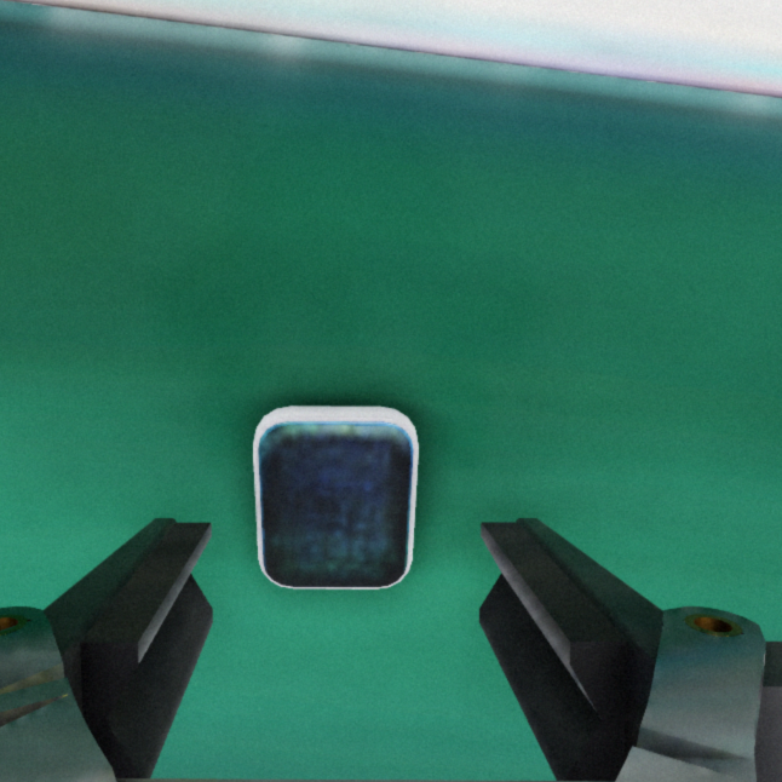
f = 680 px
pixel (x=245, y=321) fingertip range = 2.3 inches.
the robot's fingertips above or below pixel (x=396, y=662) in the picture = Above.
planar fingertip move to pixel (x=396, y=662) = Right 0.6 inches and down 1.7 inches.
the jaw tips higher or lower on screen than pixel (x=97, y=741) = Higher.
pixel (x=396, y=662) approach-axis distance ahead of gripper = 1.6 inches.
